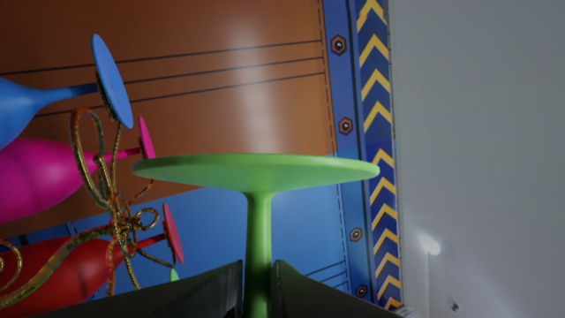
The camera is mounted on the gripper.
**I'd like the distance from the camera to the wine glass rack at pixel (x=130, y=225). Measure in metres. Just the number.**
0.233

**I'd like the distance from the camera to the light green wine glass at pixel (x=245, y=176). Measure in metres. Just the number.**
0.065

**I'd like the distance from the camera to the surface at (x=364, y=110). Measure in metres. Just the number.**
0.737

**I'd like the distance from the camera to the surface at (x=69, y=248). Measure in metres. Just the number.**
0.221

**I'd like the distance from the camera to the surface at (x=100, y=111). Measure in metres. Just the number.**
0.520

**I'd like the distance from the camera to the surface at (x=360, y=109). Measure in metres. Just the number.**
0.733

